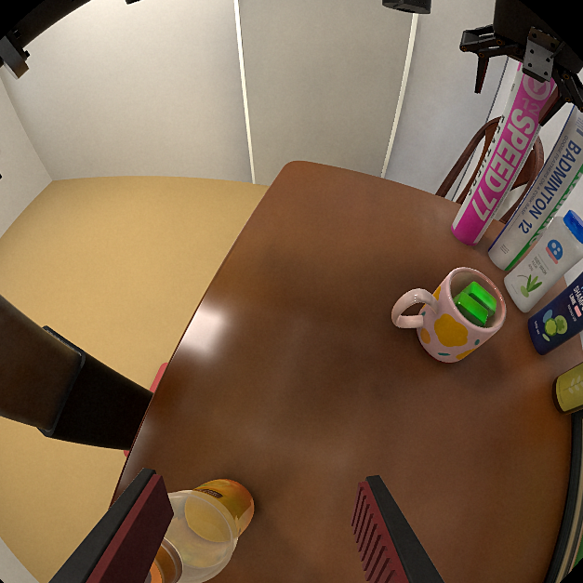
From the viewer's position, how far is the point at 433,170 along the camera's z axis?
133.4cm

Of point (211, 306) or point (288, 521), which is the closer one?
point (288, 521)

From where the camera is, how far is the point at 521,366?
322 mm

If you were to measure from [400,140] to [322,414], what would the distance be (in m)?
1.506

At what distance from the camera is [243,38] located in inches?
38.04

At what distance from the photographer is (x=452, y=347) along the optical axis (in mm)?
292

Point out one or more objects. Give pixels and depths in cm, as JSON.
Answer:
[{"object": "navy pump bottle", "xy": [579, 303], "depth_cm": 24.0}, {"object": "orange capped juice bottle", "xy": [198, 560], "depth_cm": 8.4}, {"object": "pink patterned mug", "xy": [453, 346], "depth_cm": 29.0}, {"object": "white body wash bottle", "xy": [542, 267], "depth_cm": 31.5}]

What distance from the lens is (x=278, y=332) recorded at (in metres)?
0.358

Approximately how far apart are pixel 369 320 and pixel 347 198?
28.1 centimetres

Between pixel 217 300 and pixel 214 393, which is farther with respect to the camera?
pixel 217 300

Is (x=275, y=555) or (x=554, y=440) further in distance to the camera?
(x=554, y=440)

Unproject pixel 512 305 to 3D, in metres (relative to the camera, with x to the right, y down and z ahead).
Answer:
(0.421, 0.018, 0.390)

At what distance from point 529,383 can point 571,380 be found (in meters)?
0.083

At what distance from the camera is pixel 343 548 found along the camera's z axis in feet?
0.660

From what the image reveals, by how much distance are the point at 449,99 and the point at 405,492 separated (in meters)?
1.566

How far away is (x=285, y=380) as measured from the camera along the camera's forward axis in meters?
0.320

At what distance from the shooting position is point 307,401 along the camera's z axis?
30.6 centimetres

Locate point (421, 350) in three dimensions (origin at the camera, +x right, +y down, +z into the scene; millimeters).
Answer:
(185, 80, 344)
